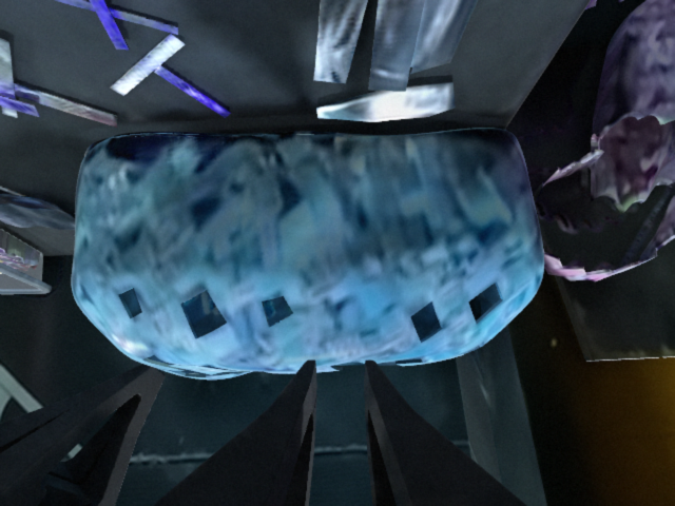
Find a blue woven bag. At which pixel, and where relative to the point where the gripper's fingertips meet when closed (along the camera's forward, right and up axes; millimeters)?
(402,284), offset (25, 25, 28)

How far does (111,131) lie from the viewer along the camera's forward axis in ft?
0.532

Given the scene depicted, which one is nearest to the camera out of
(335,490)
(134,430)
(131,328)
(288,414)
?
(288,414)

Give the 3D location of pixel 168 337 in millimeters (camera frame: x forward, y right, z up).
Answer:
(143, -71, -36)

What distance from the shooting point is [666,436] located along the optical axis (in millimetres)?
253

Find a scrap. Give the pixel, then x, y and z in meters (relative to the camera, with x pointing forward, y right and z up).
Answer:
(18,90), at (0.135, -0.127, 0.065)

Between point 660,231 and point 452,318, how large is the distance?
0.243 meters

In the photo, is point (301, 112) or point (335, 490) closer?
point (301, 112)

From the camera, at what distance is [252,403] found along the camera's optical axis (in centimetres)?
26.1

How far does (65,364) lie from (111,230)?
0.636 ft

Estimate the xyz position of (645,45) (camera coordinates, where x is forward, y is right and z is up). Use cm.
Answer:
(28.6, 25.9, 17.4)

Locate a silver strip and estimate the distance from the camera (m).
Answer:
[347, 23], 0.116 m

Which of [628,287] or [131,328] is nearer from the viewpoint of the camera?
[131,328]

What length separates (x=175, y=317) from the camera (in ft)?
0.462

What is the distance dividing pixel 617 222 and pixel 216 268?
0.328 m

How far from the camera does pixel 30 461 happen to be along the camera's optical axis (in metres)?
0.135

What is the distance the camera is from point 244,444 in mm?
63

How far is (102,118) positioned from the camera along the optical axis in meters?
0.152

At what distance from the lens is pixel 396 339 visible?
0.464 feet

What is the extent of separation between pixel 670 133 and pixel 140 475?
1.713 feet
